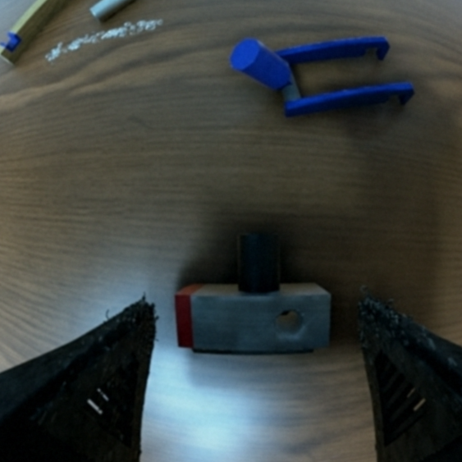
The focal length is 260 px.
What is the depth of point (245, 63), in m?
0.076
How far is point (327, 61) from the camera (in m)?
0.106
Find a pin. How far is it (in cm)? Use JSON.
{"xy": [108, 9], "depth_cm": 10.4}
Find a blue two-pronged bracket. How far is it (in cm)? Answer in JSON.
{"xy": [261, 66], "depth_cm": 7.8}
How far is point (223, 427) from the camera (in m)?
0.094
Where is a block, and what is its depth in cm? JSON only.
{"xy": [232, 312], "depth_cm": 7.4}
